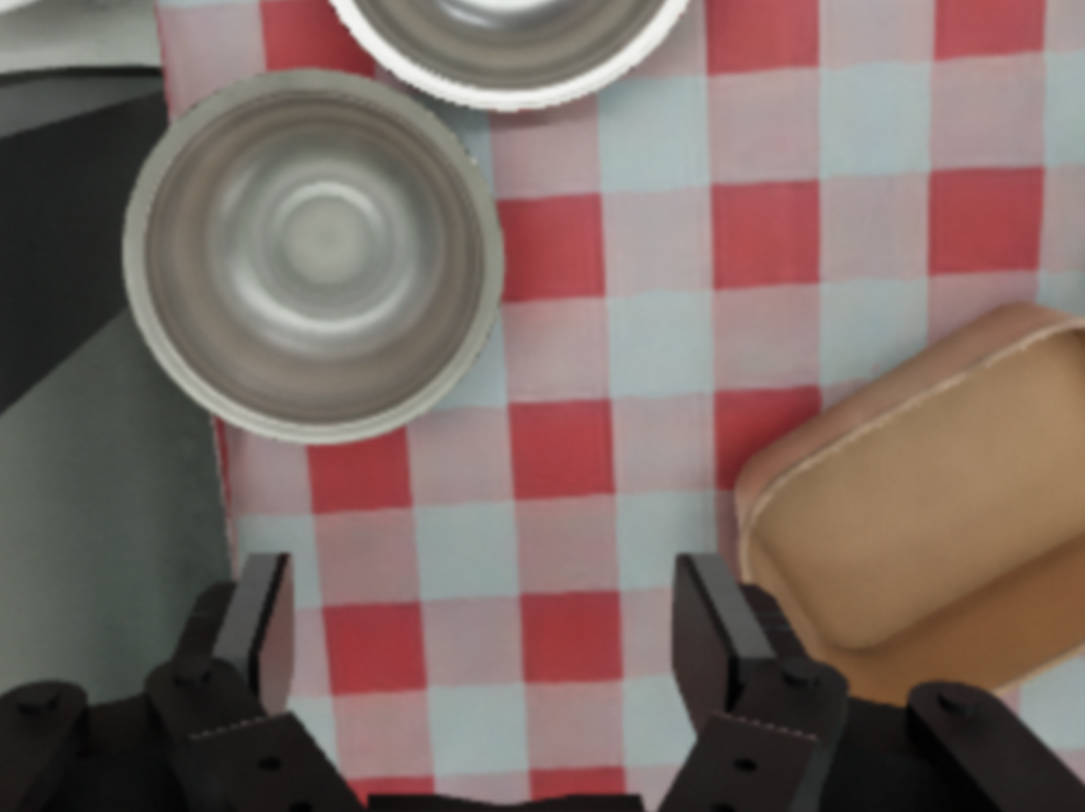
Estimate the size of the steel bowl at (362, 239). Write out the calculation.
Real size ≈ 13.3 cm
Opposite edges: (122, 257), (504, 257)
Apparent size = 504 − 122 = 382 px
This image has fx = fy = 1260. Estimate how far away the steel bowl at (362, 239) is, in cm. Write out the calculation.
Depth = focal length × real size / apparent size = 1260 × 13.3 / 382 = 43.9 cm
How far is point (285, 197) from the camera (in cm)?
47.8
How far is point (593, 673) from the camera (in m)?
0.521
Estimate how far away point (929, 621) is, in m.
0.499
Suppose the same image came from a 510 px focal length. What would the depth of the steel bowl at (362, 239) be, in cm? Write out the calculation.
Depth = focal length × real size / apparent size = 510 × 13.3 / 382 = 17.8 cm
